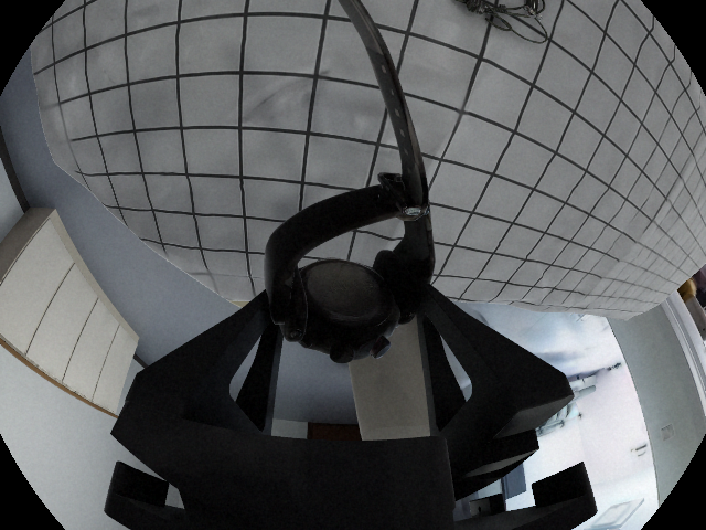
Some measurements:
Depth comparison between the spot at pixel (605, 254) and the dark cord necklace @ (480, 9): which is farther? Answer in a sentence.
As for the spot at pixel (605, 254) and the dark cord necklace @ (480, 9), the farther away is the spot at pixel (605, 254).
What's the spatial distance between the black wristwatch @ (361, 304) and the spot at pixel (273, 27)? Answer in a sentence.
Between the black wristwatch @ (361, 304) and the spot at pixel (273, 27), the distance is 158 mm.
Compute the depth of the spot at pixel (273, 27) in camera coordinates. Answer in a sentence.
The camera is separated from the spot at pixel (273, 27) by 105 mm.
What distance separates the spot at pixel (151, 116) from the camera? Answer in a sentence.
From the lens, the spot at pixel (151, 116) is about 135 mm away.
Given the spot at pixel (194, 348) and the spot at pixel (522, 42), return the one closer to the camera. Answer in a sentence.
In this photo, of the spot at pixel (194, 348) and the spot at pixel (522, 42), the one closer to the camera is the spot at pixel (194, 348).
